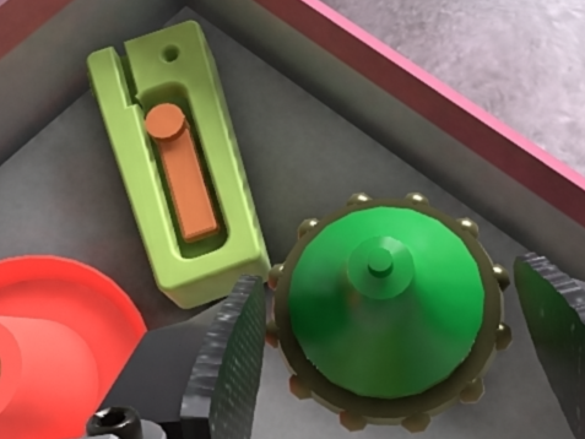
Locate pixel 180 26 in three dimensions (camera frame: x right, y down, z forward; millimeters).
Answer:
(-29, -51, 189)

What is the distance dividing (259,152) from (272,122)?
0.010m

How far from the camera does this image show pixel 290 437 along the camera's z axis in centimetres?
16.2

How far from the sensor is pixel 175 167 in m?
0.176

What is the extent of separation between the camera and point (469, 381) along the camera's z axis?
125mm

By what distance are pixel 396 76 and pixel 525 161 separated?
0.035 metres

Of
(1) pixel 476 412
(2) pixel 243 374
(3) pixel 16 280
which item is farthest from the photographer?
(3) pixel 16 280

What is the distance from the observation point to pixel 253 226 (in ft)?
0.541

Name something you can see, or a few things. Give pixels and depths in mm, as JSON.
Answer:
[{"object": "lime green toy", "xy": [179, 147], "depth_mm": 178}]

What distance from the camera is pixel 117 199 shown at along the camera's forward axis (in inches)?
7.53

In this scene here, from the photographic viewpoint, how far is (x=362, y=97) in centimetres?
18.1

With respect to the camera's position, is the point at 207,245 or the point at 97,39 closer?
the point at 207,245

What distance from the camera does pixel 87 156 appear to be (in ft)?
0.648

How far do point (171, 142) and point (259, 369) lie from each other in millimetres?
79

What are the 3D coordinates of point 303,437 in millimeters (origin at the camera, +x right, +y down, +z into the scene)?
(3, 51, 162)

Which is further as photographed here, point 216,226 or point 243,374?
point 216,226

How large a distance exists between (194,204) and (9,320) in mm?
48

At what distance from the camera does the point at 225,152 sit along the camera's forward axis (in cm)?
17.3
